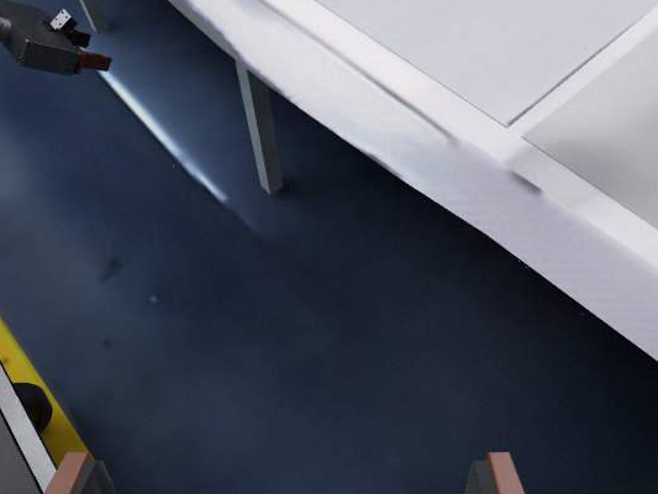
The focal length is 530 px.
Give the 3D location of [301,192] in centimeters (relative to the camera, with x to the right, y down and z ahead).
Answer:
(-6.8, -14.0, 134.2)

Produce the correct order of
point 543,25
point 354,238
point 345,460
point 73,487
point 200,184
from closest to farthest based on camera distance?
point 73,487, point 543,25, point 345,460, point 354,238, point 200,184

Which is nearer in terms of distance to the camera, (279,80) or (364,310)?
(279,80)

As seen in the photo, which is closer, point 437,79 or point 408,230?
point 437,79

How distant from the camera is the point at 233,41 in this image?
0.632 meters

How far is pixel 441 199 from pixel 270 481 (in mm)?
710

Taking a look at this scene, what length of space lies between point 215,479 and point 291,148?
821mm

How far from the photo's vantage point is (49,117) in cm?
149.4

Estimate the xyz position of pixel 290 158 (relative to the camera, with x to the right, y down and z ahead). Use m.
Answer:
(-0.100, -0.234, 1.400)

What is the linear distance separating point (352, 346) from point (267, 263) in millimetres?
281

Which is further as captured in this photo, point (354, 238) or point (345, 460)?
point (354, 238)

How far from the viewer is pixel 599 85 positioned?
1.584 ft

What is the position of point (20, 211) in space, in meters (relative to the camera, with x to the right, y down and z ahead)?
(-0.763, -0.088, 1.328)

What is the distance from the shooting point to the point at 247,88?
105.3 cm

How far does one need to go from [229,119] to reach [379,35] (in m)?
1.019

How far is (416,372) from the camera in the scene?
43.11 inches

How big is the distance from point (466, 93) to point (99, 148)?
3.972 ft

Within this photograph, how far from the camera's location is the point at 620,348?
1.111 m

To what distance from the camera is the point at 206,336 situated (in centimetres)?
114.6

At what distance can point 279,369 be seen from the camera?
110.5cm

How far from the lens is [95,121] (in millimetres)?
1483

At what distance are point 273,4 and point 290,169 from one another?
82.5 centimetres

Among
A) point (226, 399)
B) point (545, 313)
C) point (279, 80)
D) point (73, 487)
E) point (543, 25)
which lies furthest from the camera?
point (545, 313)
